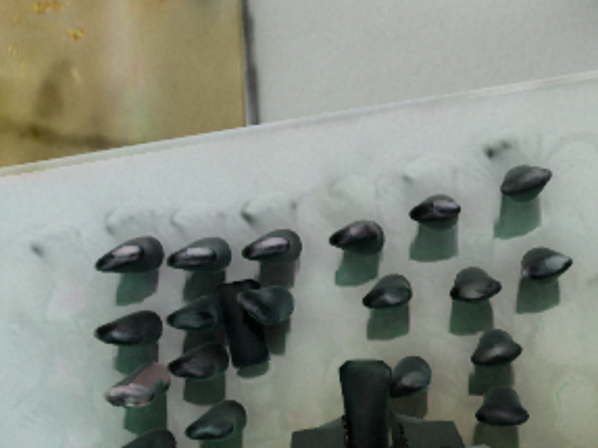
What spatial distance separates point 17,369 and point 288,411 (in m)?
0.086

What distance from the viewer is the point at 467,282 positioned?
239 mm

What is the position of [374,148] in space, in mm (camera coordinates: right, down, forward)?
(22, -22, 267)

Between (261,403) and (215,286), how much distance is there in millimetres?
37

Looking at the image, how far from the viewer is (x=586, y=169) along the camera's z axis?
0.846 feet

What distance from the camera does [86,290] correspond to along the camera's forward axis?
0.281m

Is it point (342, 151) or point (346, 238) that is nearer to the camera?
point (346, 238)

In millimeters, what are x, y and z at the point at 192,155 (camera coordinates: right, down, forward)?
(-32, -21, 276)

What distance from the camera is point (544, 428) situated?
0.258 meters

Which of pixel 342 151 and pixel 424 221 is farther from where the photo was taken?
pixel 342 151

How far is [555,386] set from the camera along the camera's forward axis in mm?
258

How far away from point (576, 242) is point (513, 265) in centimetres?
1.9

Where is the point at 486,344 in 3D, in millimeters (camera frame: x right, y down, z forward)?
(50, 32, 241)

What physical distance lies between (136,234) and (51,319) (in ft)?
0.124

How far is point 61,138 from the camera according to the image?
14.80 inches

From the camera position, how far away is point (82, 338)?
28.2cm

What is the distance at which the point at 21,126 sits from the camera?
1.255 ft

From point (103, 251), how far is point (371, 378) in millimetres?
100

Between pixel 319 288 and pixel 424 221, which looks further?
pixel 319 288

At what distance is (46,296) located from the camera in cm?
28.3

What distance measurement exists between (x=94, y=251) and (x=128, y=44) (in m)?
0.124
